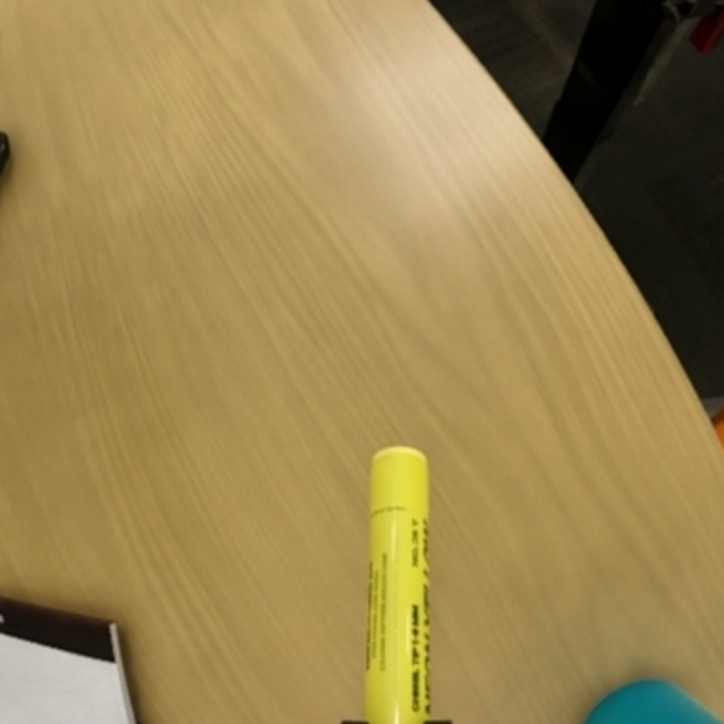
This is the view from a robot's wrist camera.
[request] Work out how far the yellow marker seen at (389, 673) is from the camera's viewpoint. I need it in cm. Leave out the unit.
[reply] 12.2
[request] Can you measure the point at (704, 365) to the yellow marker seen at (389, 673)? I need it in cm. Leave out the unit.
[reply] 106.1
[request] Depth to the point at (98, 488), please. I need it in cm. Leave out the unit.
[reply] 27.0
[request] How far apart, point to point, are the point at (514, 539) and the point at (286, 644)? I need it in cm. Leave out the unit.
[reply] 12.3
